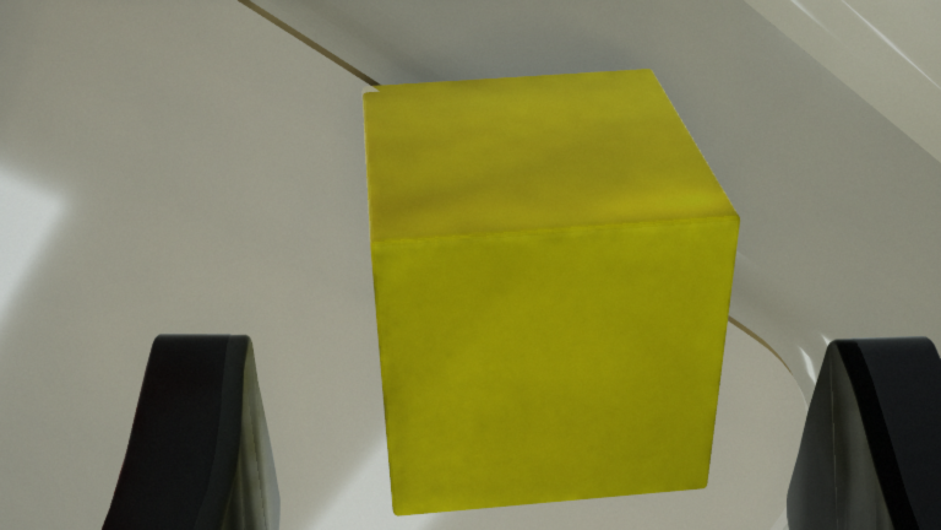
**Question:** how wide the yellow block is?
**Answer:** Around 25 mm.

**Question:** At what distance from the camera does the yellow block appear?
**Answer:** Around 78 mm.

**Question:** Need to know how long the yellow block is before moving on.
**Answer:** Around 35 mm.

